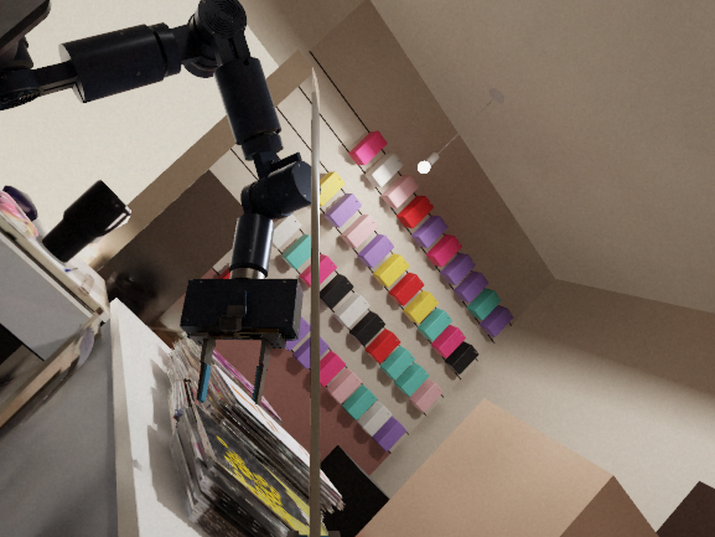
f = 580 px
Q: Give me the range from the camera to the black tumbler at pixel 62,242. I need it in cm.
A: Close to 135.1 cm.
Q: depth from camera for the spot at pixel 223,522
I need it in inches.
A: Roughly 25.7 in from the viewpoint.
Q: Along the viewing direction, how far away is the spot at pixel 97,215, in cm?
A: About 136.4 cm from the camera.
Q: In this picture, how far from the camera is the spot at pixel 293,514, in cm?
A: Roughly 76.9 cm from the viewpoint.
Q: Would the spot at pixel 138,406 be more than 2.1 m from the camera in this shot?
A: Nope.
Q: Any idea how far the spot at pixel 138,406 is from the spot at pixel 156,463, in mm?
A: About 170 mm apart.
